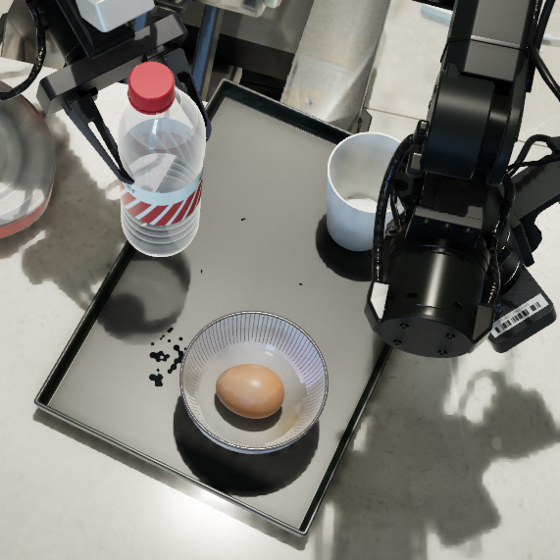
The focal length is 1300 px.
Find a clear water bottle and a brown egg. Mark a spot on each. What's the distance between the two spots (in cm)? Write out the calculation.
Clear water bottle: at (168, 177), depth ~ 92.7 cm
Brown egg: at (247, 383), depth ~ 101.6 cm
Difference across the image ~ 16.7 cm
Depth difference = 101.6 - 92.7 = 8.9 cm
Total distance = sqrt(difference across the image**2 + depth difference**2) = sqrt(16.7**2 + 8.9**2) = 18.9 cm
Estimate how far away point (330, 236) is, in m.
1.137
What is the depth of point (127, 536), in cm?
102.5
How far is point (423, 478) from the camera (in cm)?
105.1
